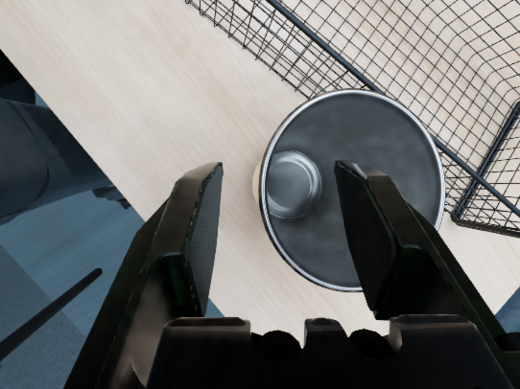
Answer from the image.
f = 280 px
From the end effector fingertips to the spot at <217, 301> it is 14.9 cm.
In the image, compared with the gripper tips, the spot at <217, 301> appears lower.
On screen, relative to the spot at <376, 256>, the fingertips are higher.
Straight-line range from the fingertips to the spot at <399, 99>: 18.9 cm.
